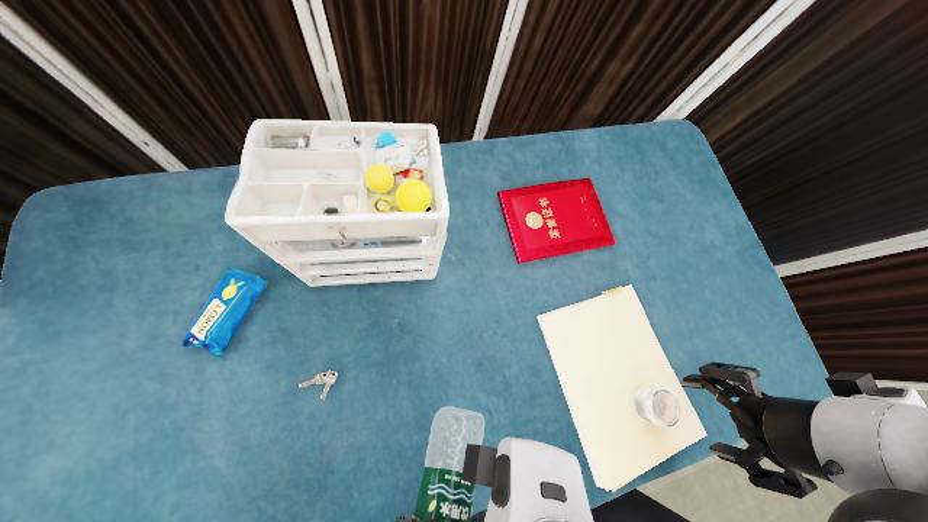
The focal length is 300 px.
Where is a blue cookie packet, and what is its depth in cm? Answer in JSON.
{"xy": [225, 305], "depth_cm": 45.5}
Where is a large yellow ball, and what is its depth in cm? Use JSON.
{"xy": [415, 202], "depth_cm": 34.3}
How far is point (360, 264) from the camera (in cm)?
46.5
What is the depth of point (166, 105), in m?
0.71
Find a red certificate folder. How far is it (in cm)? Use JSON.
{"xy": [538, 219], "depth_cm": 60.5}
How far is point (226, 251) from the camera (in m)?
0.50
